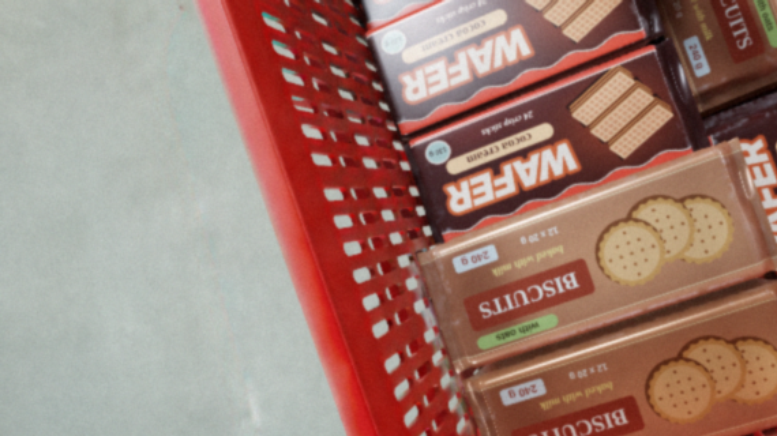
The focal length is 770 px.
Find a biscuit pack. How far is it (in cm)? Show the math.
Location: (532, 262)
Endpoints: (436, 311), (761, 202)
Size in pixels = √((761 − 436)² + (311 − 202)²) = 343 px
Actual size ≈ 21.4 cm
Depth = focal length × actual size ÷ size in pixels = 770 × 21.4 ÷ 343 = 48.0 cm
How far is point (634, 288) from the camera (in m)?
0.481
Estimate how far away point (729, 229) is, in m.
0.468
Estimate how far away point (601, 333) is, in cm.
50.8
